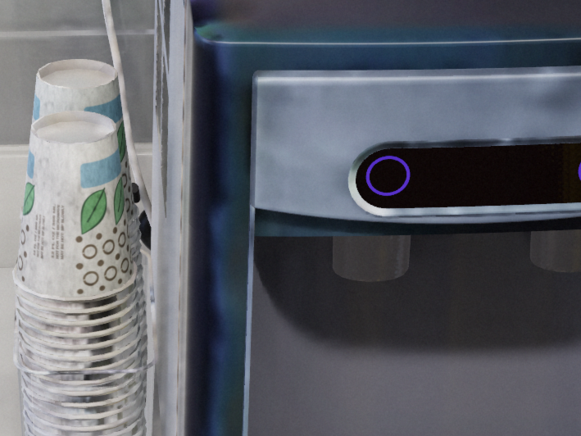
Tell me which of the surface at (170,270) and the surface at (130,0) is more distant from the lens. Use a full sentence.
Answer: As for the surface at (170,270) and the surface at (130,0), the farther away is the surface at (130,0).
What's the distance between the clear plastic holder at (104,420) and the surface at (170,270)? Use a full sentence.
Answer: distance from the clear plastic holder at (104,420) to the surface at (170,270) is roughly 0.4 feet
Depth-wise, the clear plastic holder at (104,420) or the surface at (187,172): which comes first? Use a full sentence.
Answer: Weighing the clear plastic holder at (104,420) against the surface at (187,172) for camera distance, the nearer is the surface at (187,172).
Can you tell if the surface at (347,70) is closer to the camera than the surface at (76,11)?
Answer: Yes
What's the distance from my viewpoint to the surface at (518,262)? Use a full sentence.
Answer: The distance between the camera and the surface at (518,262) comes out to 5.9 feet.
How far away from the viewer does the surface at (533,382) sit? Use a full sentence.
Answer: The depth of the surface at (533,382) is 6.0 feet.
